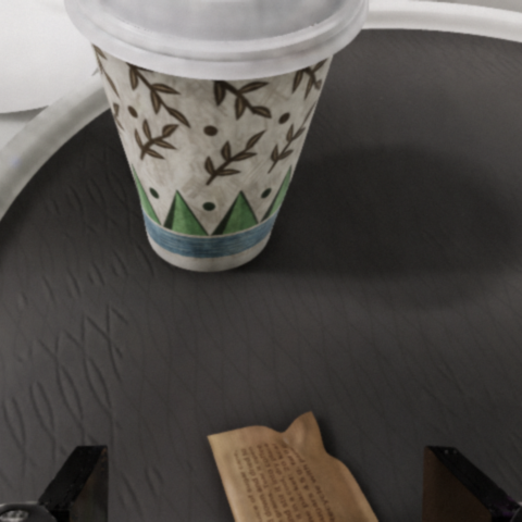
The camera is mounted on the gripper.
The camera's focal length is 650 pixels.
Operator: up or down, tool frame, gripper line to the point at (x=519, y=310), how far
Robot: Up 28mm
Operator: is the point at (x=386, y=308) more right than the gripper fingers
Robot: Yes
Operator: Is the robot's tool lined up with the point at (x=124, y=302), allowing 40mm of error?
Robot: No
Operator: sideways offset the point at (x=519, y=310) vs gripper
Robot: Right 109mm
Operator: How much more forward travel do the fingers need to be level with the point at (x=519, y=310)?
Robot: Approximately 101mm
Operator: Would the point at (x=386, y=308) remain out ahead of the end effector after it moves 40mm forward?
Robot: Yes
